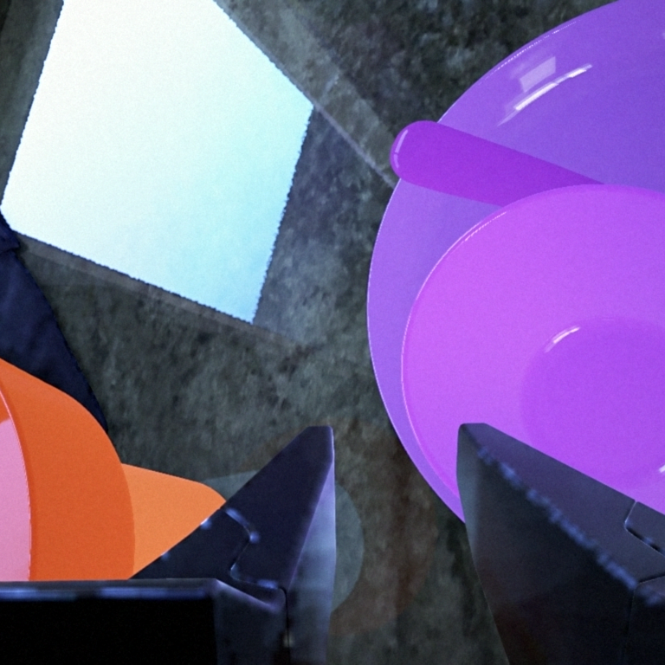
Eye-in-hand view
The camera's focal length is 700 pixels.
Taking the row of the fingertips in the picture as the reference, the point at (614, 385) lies above it.
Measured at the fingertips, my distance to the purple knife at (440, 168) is 146 millimetres.
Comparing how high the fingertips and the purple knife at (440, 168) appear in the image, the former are lower.
